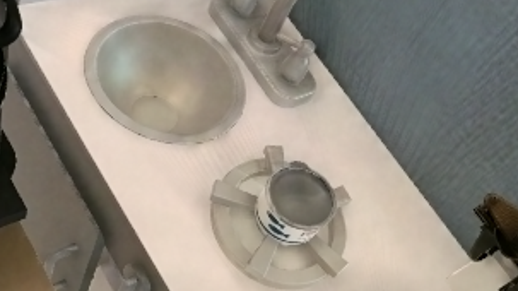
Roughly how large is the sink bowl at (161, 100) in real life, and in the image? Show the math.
Real size ≈ 16.2 cm
Edge pixels: (90, 42), (240, 118)
Apparent size = √((240 − 90)² + (118 − 42)²) = 168 px
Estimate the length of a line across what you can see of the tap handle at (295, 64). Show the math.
Real size ≈ 4.6 cm
Edge pixels: (295, 39), (295, 83)
Apparent size = 83 − 39 = 44 px
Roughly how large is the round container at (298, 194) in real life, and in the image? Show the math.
Real size ≈ 7.1 cm
Edge pixels: (265, 232), (322, 176)
Apparent size = √((322 − 265)² + (232 − 176)²) = 80 px
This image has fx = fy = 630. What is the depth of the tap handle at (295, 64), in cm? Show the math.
Distance = focal length × real size / apparent size = 630 × 4.6 / 44 = 65.9 cm
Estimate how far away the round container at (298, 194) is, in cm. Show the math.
Distance = focal length × real size / apparent size = 630 × 7.1 / 80 = 55.9 cm
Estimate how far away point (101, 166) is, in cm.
54.2
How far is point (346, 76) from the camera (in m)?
0.698
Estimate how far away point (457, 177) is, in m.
0.623
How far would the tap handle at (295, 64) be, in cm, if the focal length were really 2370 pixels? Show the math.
Distance = focal length × real size / apparent size = 2370 × 4.6 / 44 = 247.8 cm
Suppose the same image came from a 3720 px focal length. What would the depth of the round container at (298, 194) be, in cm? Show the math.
Distance = focal length × real size / apparent size = 3720 × 7.1 / 80 = 330.1 cm
